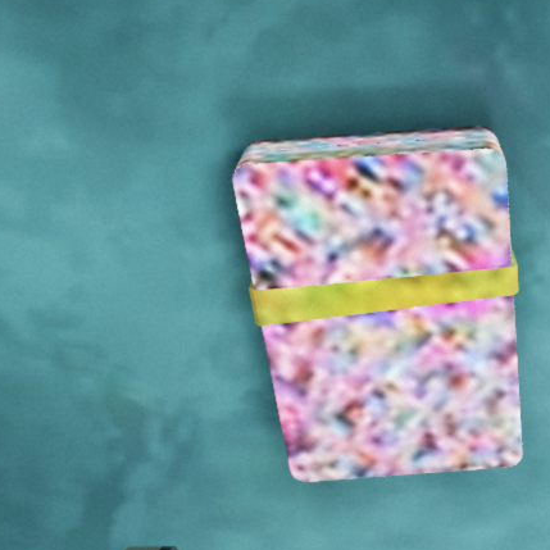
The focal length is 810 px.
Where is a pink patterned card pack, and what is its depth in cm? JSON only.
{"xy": [341, 263], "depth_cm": 17.5}
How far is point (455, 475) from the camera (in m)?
0.218
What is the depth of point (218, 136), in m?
0.179
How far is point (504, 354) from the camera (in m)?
0.185
